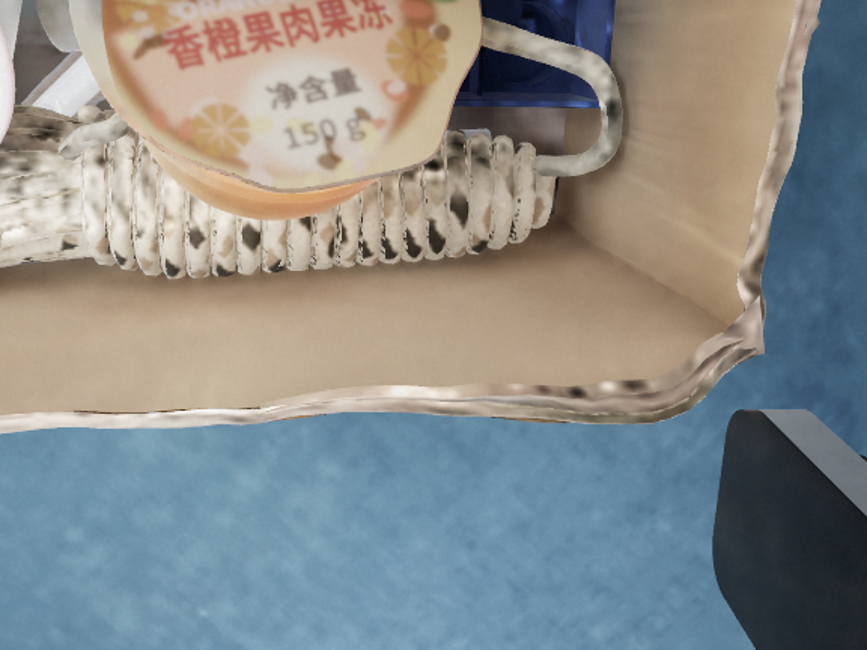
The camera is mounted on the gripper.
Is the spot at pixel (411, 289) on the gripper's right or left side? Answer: Right.
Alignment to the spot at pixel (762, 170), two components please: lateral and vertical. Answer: Right 0.076 m / up 0.023 m.
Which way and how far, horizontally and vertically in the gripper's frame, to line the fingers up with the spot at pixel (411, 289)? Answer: Right 0.016 m / down 0.018 m.
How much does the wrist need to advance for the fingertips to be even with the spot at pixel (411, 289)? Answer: 0.136 m.
